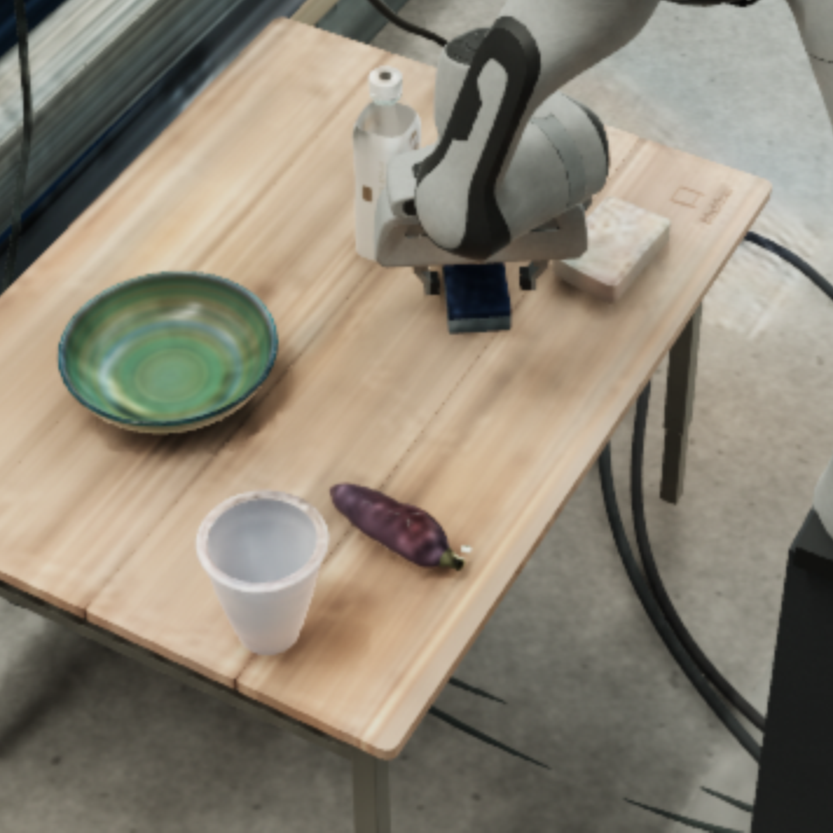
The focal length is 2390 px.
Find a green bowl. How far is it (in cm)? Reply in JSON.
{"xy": [164, 352], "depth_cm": 225.7}
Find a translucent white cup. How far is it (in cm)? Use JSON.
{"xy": [242, 532], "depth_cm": 199.0}
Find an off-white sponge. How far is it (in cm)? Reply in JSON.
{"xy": [623, 258], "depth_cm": 232.4}
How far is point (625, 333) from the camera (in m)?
2.28
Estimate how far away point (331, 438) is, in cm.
218.1
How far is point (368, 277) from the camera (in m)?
2.35
